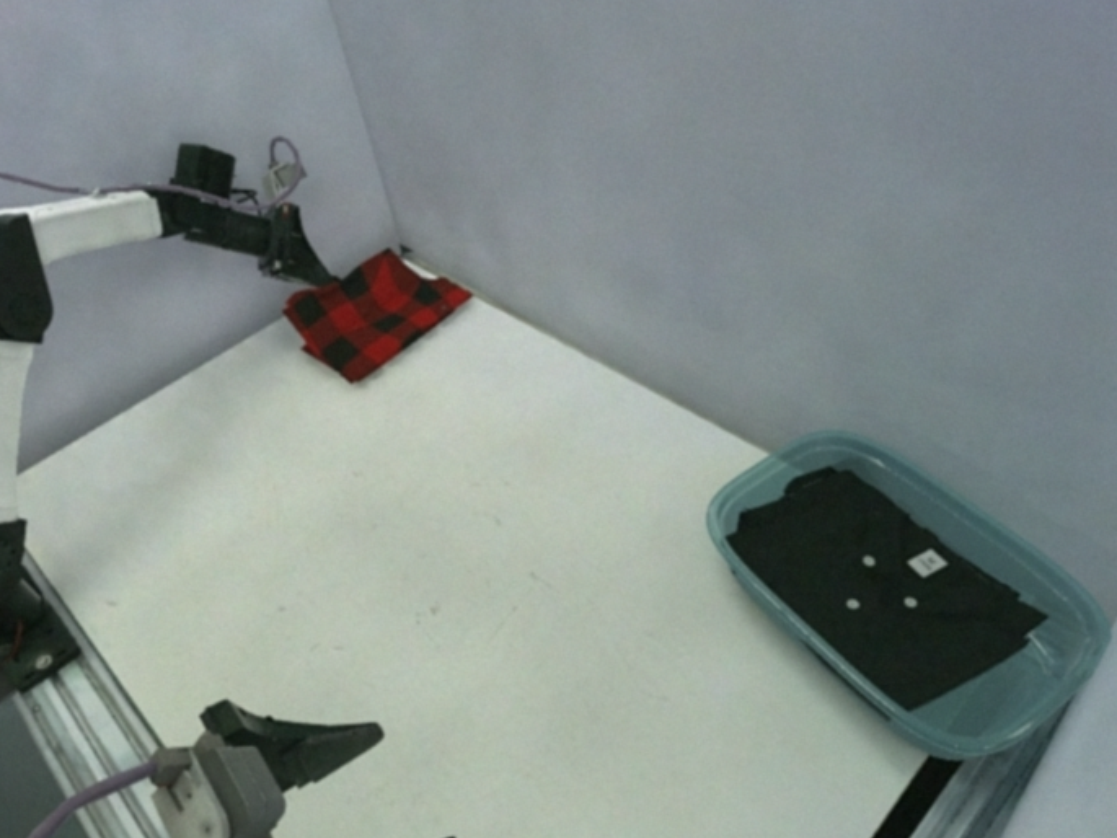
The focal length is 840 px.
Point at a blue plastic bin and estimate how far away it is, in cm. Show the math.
Position in the image: (943, 721)
Endpoints: (768, 455), (1047, 717)
Size in the image = √((1047 - 768)² + (717 - 455)²) = 383 px
Real size ≈ 35.6 cm
Distance = focal length · real size / size in the image = 840 · 35.6 / 383 = 78.1 cm
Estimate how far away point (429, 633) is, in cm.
89.3
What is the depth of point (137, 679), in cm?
89.8
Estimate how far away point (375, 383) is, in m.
1.19
